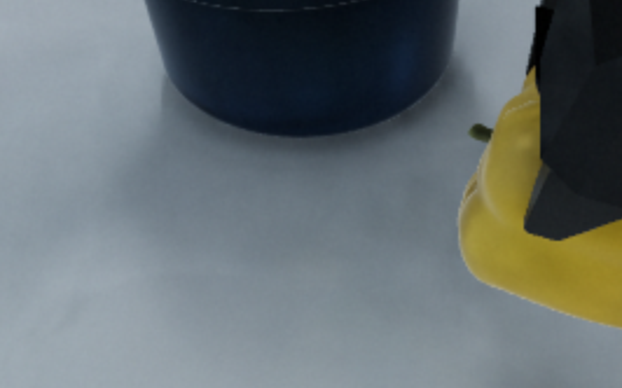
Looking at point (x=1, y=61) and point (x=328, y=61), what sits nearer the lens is point (x=328, y=61).
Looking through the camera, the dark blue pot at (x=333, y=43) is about 31 cm away.
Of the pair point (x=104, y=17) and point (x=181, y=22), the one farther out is point (x=104, y=17).
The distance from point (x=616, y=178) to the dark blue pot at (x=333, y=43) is 22 cm.
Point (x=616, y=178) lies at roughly 10 cm from the camera.
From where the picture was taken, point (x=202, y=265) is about 30 cm away.
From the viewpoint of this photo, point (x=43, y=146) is 36 cm away.
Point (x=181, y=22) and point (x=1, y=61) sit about 15 cm from each other.
